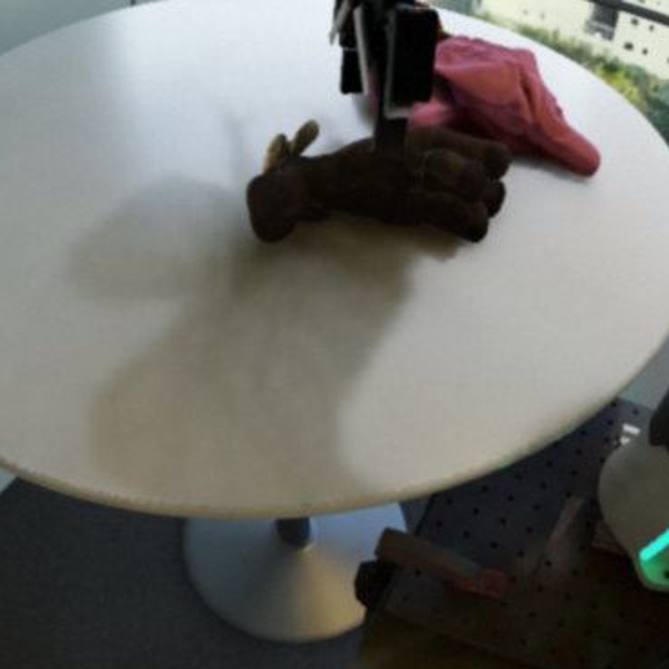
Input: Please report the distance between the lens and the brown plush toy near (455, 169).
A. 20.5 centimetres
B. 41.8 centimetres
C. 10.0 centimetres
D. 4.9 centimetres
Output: B
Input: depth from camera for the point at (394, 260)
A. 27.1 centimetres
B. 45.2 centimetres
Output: B
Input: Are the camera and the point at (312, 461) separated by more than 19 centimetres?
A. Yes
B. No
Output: A
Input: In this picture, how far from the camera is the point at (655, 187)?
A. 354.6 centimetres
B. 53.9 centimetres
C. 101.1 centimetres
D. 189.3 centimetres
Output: B
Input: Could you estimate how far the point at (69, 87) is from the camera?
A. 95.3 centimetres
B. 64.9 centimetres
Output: B
